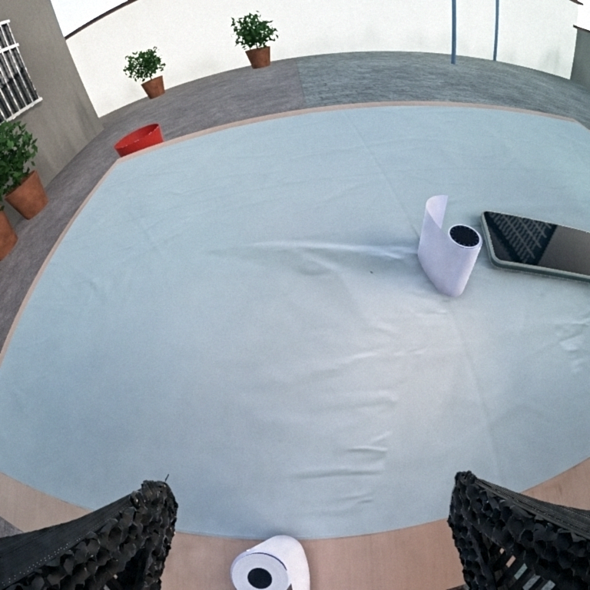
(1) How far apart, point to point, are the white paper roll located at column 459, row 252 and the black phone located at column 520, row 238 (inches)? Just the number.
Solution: 4.8
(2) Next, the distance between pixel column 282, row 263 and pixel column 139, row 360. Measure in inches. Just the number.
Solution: 6.3
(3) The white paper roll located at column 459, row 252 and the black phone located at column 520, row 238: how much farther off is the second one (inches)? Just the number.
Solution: 1.9
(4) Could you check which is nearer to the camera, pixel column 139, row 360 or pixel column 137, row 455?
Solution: pixel column 137, row 455
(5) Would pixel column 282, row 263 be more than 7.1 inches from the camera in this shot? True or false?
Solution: true
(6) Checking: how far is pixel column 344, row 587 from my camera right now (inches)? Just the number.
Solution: 4.7
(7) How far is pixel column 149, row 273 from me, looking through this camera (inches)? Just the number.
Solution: 12.1
